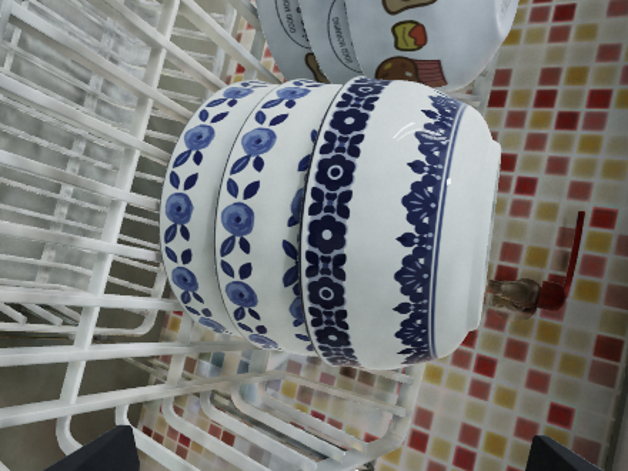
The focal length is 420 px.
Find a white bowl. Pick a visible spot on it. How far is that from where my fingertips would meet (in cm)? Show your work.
Where the fingertips would meet: pixel (328, 450), depth ≈ 10.1 cm
White bowl: pixel (367, 274), depth ≈ 16.2 cm
Ahead = object depth - fingertip depth = 16.2 - 10.1 = 6.1 cm
Right of the fingertips ≈ 1.7 cm
Down from the fingertips ≈ -3.9 cm
Distance = √(ahead² + right² + down²) = √(6.1² + 1.7² + (-3.9)²) = 7.4 cm
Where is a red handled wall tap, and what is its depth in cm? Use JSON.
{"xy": [530, 294], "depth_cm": 39.0}
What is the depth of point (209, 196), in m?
0.19
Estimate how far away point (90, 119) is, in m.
0.17
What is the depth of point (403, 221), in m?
0.16
